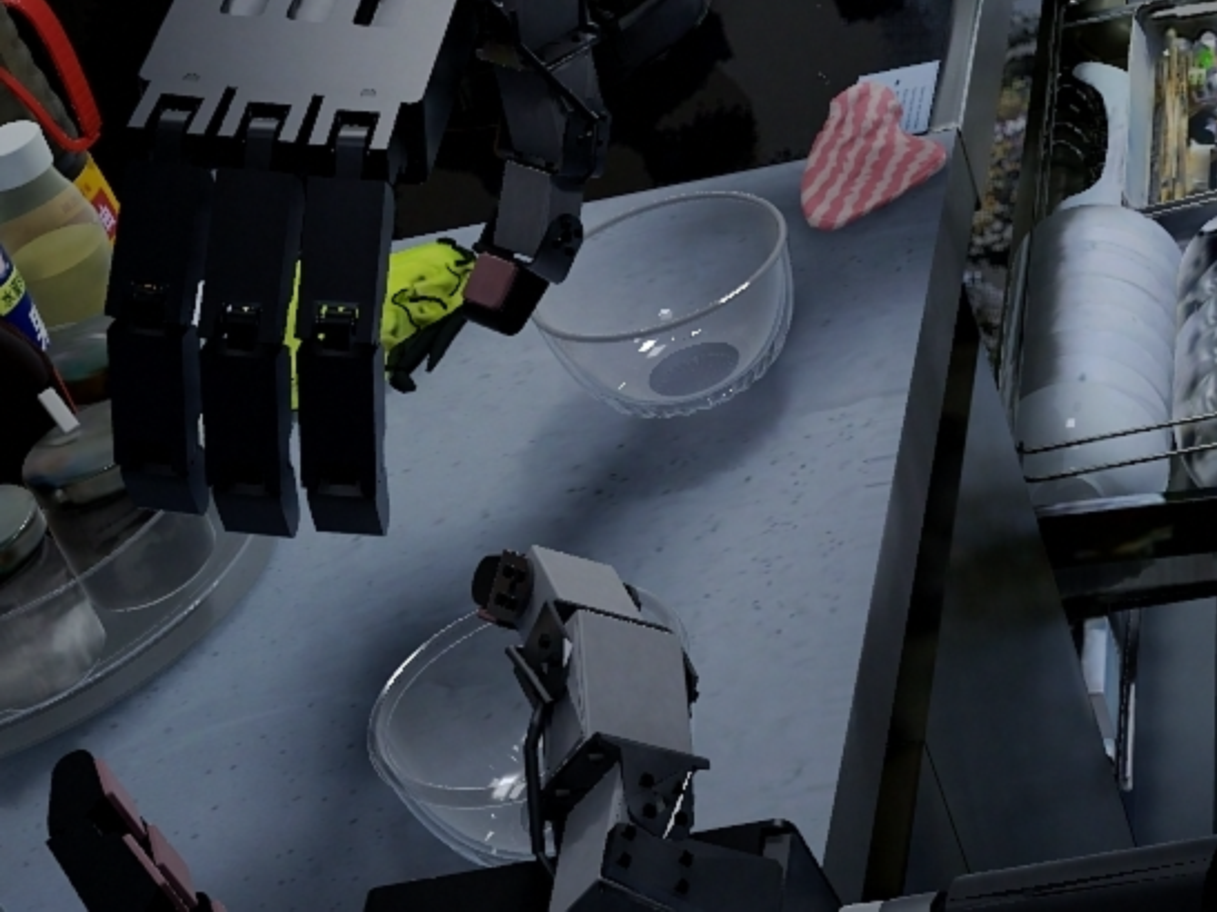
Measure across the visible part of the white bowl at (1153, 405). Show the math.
Actual size ~ 8.8 cm
Edge pixels: (1025, 372), (1159, 394)
Apparent size = sqrt((1159 - 1025)**2 + (394 - 372)**2) = 136 px
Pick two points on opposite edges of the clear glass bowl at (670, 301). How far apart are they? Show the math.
Actual size ~ 12.0 cm
Edge pixels: (550, 348), (791, 268)
Apparent size = sqrt((791 - 550)**2 + (348 - 268)**2) = 254 px
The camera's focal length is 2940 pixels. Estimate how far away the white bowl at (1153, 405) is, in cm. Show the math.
Distance from the camera = focal length * actual size / apparent size = 2940 * 8.8 / 136 = 190.2 cm
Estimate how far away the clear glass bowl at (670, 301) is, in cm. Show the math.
Distance from the camera = focal length * actual size / apparent size = 2940 * 12.0 / 254 = 138.9 cm
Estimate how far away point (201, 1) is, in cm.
111.3
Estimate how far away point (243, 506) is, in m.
1.09
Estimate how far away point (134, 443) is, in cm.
108.4
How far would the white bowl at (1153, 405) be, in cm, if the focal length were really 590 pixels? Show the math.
Distance from the camera = focal length * actual size / apparent size = 590 * 8.8 / 136 = 38.2 cm
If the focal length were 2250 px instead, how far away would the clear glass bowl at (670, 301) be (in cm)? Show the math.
Distance from the camera = focal length * actual size / apparent size = 2250 * 12.0 / 254 = 106.3 cm
